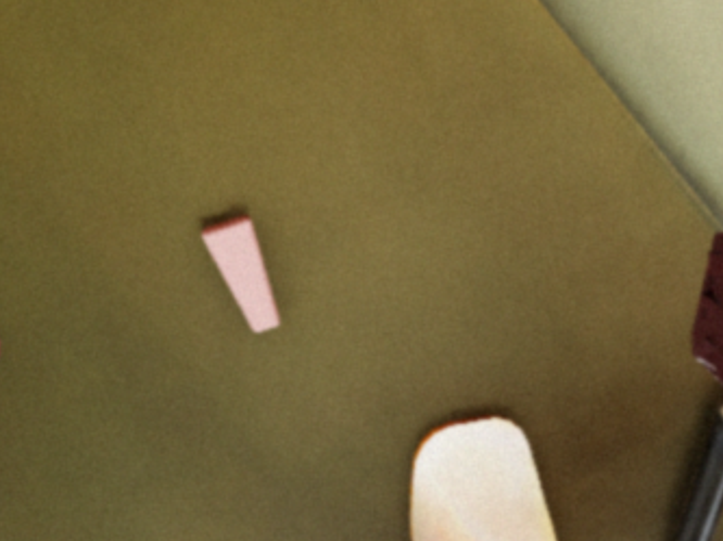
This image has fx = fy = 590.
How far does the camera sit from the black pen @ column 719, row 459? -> 0.214 meters
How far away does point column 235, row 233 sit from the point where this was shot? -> 0.158 meters
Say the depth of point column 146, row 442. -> 0.185 meters
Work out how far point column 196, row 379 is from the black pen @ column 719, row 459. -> 0.180 meters
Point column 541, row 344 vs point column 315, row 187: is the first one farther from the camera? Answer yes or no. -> yes
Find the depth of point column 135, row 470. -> 0.189 meters
